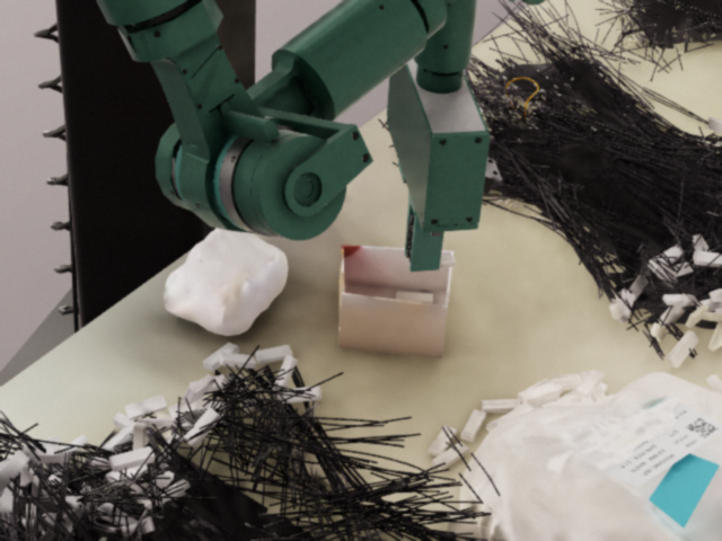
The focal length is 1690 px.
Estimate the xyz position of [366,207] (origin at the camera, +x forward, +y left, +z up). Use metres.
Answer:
(1.580, -0.005, 0.059)

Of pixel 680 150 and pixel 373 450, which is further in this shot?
pixel 680 150

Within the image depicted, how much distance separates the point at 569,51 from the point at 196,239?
18.88 inches

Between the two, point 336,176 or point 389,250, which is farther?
point 389,250

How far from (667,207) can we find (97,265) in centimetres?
54.9

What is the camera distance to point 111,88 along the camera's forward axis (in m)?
1.501

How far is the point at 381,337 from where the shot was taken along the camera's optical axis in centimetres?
141.7

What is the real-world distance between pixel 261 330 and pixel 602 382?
0.292m

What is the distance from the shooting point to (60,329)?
198.0 cm

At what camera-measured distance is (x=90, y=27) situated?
57.77 inches

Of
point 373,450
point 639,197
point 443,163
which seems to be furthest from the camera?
point 639,197

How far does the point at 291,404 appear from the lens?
1.375 m

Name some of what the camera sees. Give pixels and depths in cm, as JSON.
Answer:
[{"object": "small white block", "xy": [477, 418], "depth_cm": 136.4}]

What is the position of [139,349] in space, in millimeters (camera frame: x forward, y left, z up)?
(1415, 186, -67)

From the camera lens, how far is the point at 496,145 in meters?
1.646

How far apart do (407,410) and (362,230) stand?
23.7 cm

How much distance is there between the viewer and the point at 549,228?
1568 mm

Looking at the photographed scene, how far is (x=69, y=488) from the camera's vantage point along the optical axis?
1.271 meters
